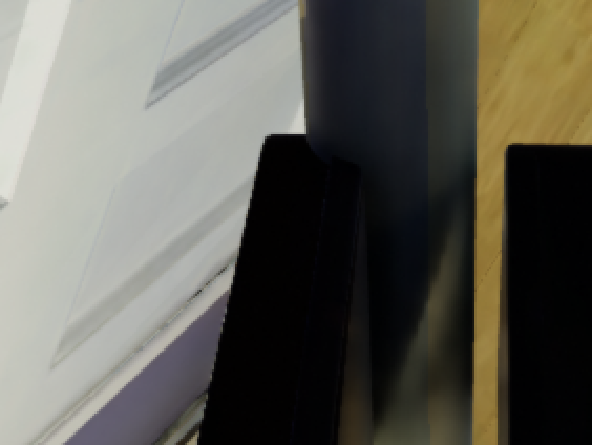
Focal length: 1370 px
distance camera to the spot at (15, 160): 3.5ft
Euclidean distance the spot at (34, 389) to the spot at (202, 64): 1.4ft
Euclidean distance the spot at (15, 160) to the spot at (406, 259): 3.3ft
